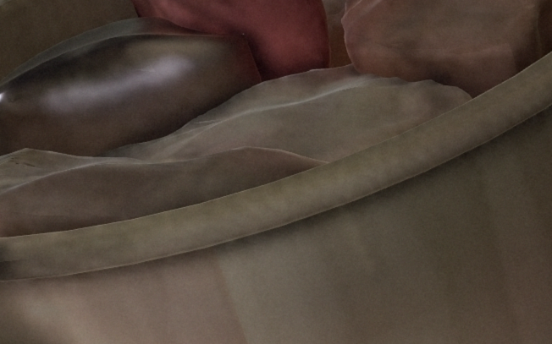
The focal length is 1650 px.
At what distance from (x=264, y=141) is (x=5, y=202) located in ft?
0.177

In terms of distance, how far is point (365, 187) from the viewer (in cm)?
27.5

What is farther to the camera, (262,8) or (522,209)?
(262,8)

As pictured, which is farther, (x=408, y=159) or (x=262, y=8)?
(x=262, y=8)

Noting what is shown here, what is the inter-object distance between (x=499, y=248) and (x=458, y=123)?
29 millimetres

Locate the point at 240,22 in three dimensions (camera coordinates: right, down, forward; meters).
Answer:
(-0.008, -0.034, 0.369)

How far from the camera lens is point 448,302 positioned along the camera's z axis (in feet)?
0.969

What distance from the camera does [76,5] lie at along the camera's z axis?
446 millimetres

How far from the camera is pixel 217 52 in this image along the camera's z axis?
357 mm

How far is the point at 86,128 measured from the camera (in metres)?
0.359

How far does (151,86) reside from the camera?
35.4 centimetres

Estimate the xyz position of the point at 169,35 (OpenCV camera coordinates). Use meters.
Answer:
(-0.023, -0.030, 0.360)

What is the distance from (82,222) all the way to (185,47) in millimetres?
63

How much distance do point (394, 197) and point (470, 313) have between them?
0.029 metres

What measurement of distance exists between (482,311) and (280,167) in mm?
45

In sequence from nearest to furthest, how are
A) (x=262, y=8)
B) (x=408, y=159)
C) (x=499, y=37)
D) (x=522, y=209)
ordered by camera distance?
1. (x=408, y=159)
2. (x=522, y=209)
3. (x=499, y=37)
4. (x=262, y=8)

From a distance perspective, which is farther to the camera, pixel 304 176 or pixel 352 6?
pixel 352 6

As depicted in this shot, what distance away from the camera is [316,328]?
0.953 feet

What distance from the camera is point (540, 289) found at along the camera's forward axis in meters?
0.305

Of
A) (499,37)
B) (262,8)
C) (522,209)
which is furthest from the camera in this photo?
(262,8)

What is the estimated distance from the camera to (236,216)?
0.898 feet

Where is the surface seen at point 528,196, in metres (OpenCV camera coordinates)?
(0.045, 0.004, 0.298)

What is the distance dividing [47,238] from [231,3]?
101 millimetres
